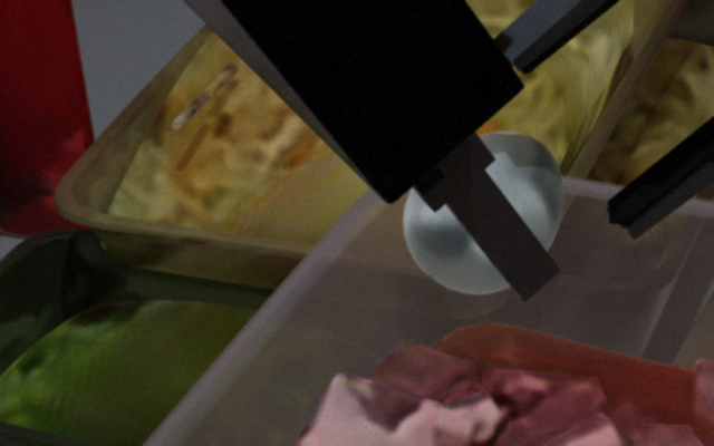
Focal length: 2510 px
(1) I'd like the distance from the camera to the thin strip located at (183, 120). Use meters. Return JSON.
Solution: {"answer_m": 1.30}
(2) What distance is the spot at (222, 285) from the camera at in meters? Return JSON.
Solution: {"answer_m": 1.33}
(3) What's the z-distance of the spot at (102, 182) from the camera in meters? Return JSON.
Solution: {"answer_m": 1.33}
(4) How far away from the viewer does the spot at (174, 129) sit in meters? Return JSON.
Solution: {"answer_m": 1.34}
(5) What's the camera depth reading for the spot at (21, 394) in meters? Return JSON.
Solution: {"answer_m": 1.26}
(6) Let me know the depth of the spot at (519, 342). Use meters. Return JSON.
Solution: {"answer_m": 1.12}
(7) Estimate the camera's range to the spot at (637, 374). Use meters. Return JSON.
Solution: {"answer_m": 1.10}
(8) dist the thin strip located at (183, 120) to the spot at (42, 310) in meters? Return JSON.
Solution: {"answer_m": 0.14}
